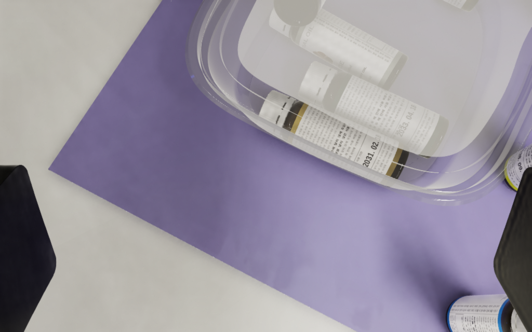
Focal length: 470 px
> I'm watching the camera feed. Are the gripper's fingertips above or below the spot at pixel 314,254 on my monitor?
above
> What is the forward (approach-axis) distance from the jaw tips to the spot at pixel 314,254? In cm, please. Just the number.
11.5
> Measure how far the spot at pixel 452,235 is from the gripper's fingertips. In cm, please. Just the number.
19.6
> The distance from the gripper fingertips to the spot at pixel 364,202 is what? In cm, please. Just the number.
18.0
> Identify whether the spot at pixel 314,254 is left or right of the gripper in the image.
right
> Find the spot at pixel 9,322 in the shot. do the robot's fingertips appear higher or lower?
higher
